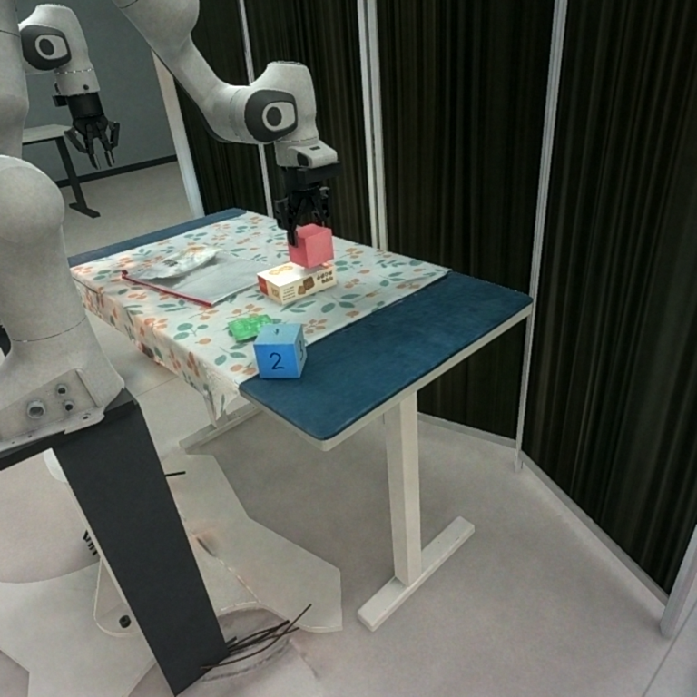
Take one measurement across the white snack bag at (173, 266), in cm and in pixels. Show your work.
True span ≈ 20.0 cm
Edge pixels: (148, 279), (217, 246)
Span in pixels = √((217 − 148)² + (279 − 246)²) = 76 px
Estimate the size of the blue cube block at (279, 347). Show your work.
True span ≈ 9.3 cm
Edge pixels: (279, 324), (280, 377)
Span in pixels = √((280 − 279)² + (377 − 324)²) = 53 px
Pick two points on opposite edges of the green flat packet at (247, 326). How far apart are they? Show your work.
True span ≈ 8.5 cm
Edge pixels: (232, 332), (272, 319)
Span in pixels = √((272 − 232)² + (332 − 319)²) = 42 px
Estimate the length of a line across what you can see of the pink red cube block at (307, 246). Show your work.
True span ≈ 9.7 cm
Edge pixels: (288, 249), (333, 243)
Span in pixels = √((333 − 288)² + (249 − 243)²) = 45 px
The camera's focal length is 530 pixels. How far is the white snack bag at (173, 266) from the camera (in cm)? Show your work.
Distance = focal length × true span / span in pixels = 530 × 20.0 / 76 = 139.5 cm
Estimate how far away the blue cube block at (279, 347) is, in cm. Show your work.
Distance = focal length × true span / span in pixels = 530 × 9.3 / 53 = 93.0 cm
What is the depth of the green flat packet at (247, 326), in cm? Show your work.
Distance = focal length × true span / span in pixels = 530 × 8.5 / 42 = 107.3 cm
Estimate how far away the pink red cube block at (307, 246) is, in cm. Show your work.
Distance = focal length × true span / span in pixels = 530 × 9.7 / 45 = 114.2 cm
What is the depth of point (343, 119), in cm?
147.8
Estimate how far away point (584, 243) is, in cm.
115.6
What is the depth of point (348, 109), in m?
1.452
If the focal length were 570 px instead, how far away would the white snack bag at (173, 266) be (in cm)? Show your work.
Distance = focal length × true span / span in pixels = 570 × 20.0 / 76 = 150.0 cm
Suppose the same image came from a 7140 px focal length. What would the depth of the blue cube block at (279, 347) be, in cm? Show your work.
Distance = focal length × true span / span in pixels = 7140 × 9.3 / 53 = 1252.9 cm
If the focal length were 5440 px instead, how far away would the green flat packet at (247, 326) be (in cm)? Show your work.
Distance = focal length × true span / span in pixels = 5440 × 8.5 / 42 = 1101.0 cm
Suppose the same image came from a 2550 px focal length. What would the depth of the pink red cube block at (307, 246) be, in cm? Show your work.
Distance = focal length × true span / span in pixels = 2550 × 9.7 / 45 = 549.7 cm
